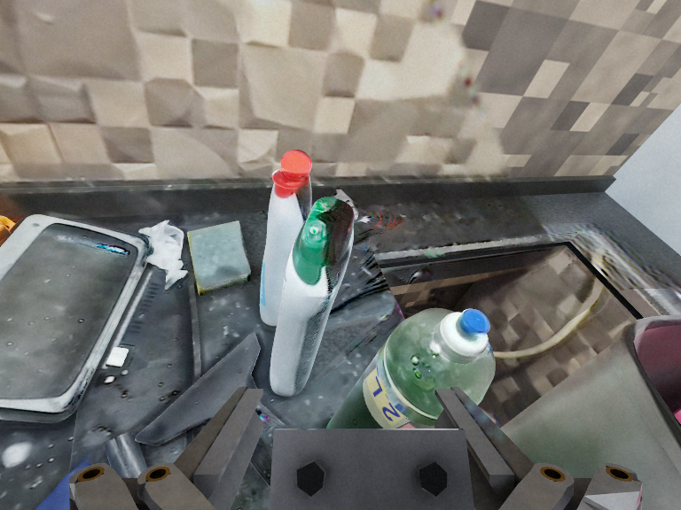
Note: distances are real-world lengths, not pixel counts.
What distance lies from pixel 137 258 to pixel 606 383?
54.2 cm

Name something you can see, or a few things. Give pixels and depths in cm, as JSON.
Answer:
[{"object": "white bottle", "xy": [334, 222], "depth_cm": 25.0}, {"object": "white crumpled wipe", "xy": [166, 232], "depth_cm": 55.2}, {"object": "dark grey squeegee", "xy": [200, 410], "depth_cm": 39.0}]

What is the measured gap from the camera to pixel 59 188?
0.522 m

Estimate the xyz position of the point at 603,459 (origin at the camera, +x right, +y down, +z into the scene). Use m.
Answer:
(0.166, 0.129, 0.221)

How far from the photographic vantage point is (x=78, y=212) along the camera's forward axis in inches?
21.28

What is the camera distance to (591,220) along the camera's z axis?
0.886 meters

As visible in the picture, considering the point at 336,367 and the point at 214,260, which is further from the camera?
the point at 214,260

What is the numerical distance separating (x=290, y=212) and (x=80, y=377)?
29.8 centimetres

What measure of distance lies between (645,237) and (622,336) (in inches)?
35.59

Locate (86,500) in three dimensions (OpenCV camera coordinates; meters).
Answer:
(-0.063, 0.061, 0.087)

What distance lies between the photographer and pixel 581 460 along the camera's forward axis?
0.236m

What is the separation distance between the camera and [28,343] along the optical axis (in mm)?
392

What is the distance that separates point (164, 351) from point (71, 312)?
0.118 metres

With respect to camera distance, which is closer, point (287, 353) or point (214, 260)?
point (287, 353)

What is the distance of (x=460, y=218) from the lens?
77.1cm

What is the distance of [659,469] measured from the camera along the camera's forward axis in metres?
0.189

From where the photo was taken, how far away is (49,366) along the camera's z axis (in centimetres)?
38.4
